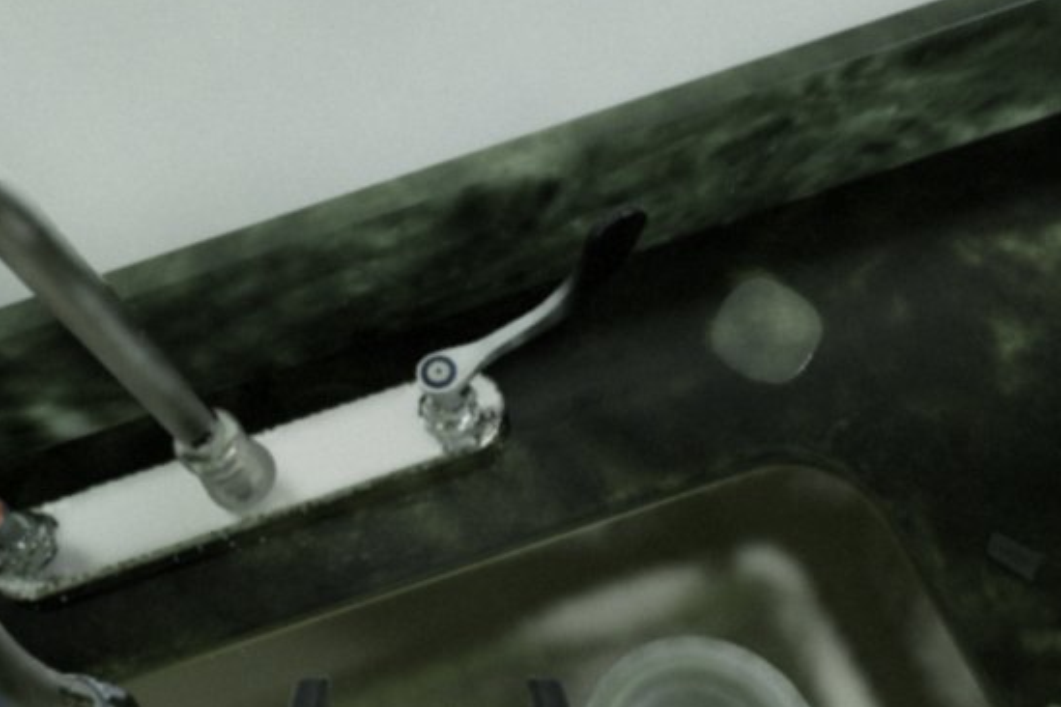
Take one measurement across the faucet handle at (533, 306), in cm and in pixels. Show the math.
True size ≈ 11.7 cm
Endpoints: (424, 393), (647, 217)
Apparent size = √((647 − 424)² + (393 − 217)²) = 284 px
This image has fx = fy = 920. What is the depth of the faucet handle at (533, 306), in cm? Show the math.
Distance = focal length × true size / apparent size = 920 × 11.7 / 284 = 37.9 cm
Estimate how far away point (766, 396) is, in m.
0.434
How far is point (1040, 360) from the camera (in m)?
0.424
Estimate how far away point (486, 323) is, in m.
0.476
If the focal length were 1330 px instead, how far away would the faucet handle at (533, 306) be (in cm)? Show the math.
Distance = focal length × true size / apparent size = 1330 × 11.7 / 284 = 54.8 cm
